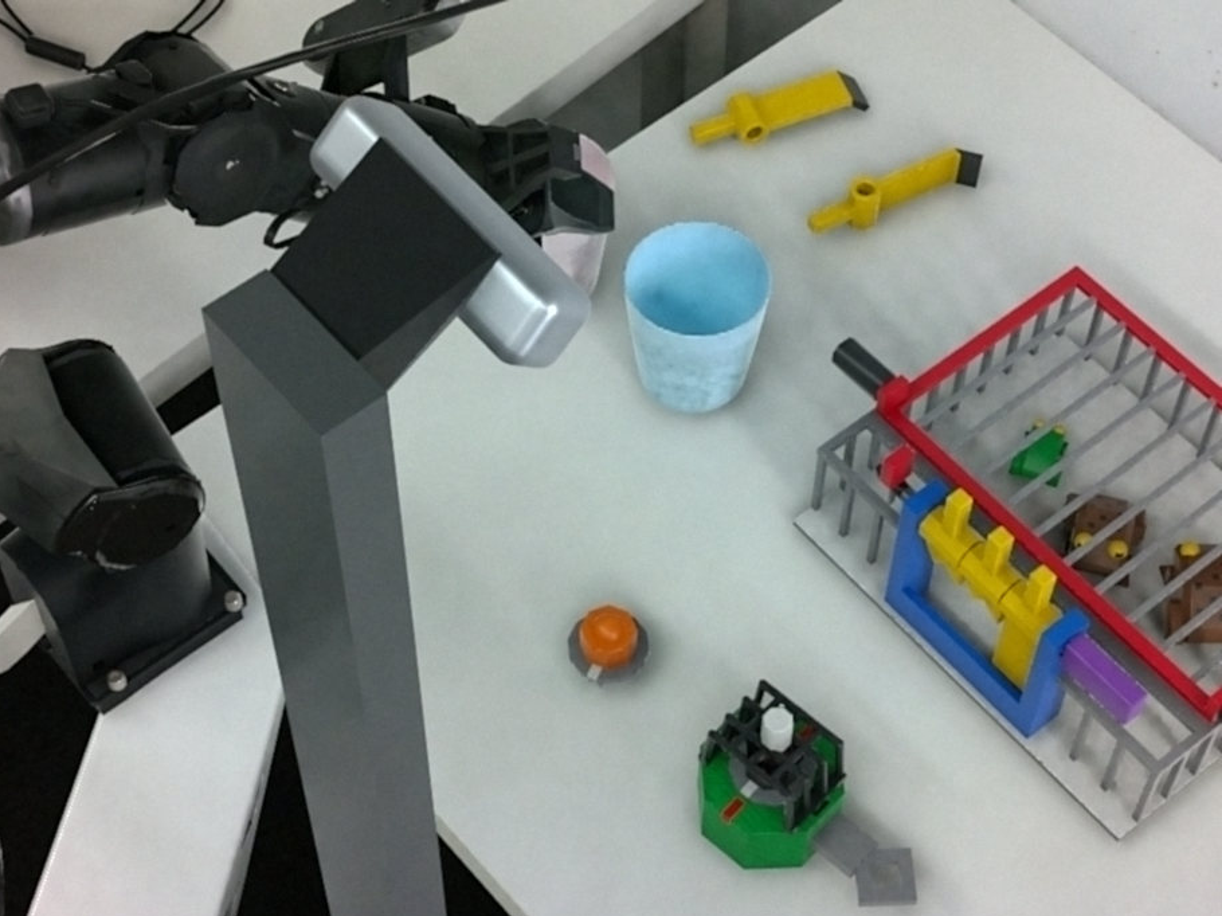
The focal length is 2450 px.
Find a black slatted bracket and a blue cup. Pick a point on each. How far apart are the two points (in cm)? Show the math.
Black slatted bracket: at (728, 739), depth: about 115.5 cm
Blue cup: at (709, 288), depth: about 130.9 cm
Gap across the image: about 22.7 cm
Depth gap = 130.9 - 115.5 = 15.4 cm
Distance = sqrt(gap across the image^2 + depth gap^2) = sqrt(22.7^2 + 15.4^2) = 27.4 cm
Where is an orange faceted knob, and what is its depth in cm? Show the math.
Pixel: (600, 639)
Edges: (577, 670), (638, 621)
Size in pixels = sqrt((638 - 577)^2 + (670 - 621)^2) = 78 px
Real size: about 4.1 cm
Distance = focal length * real size / size in pixels = 2450 * 4.1 / 78 = 128.8 cm
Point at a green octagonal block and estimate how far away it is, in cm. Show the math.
Pixel: (838, 840)
Edges: (698, 796), (913, 864)
Size in pixels = sqrt((913 - 698)^2 + (864 - 796)^2) = 225 px
Real size: about 10.5 cm
Distance = focal length * real size / size in pixels = 2450 * 10.5 / 225 = 114.3 cm
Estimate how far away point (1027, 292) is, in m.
1.350
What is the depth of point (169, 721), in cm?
121.9
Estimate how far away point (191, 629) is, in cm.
121.4
